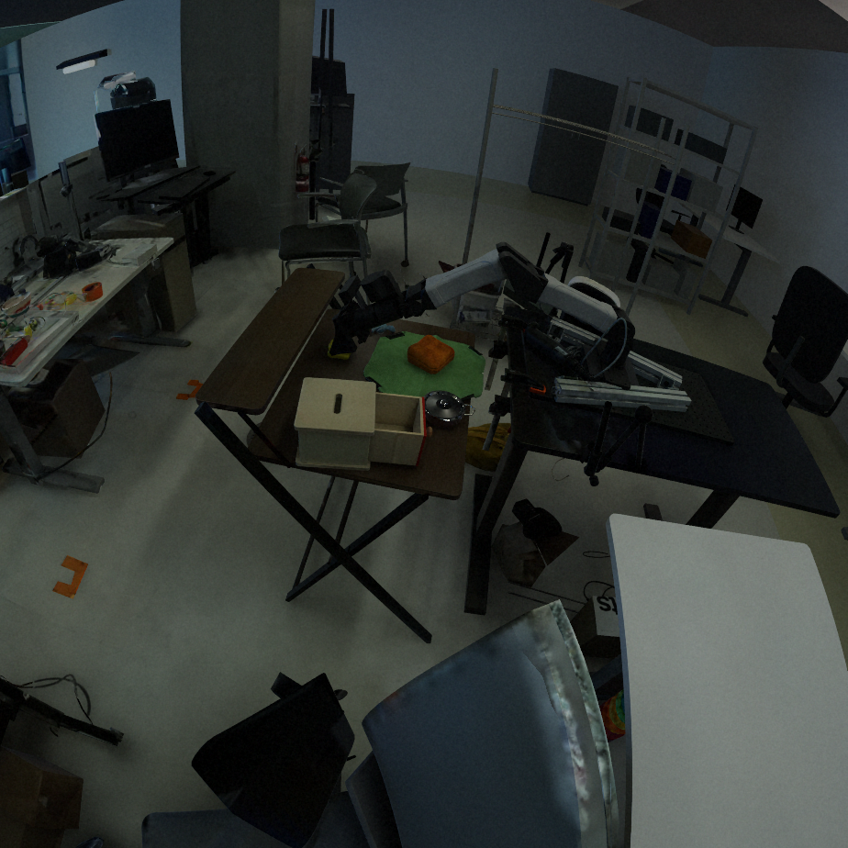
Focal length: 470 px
true length of the wooden chest: 278 mm.
width (the wooden chest): 182 mm.
the orange block at 441,353 observed depth: 1171 mm.
lens-to-wooden chest distance: 862 mm.
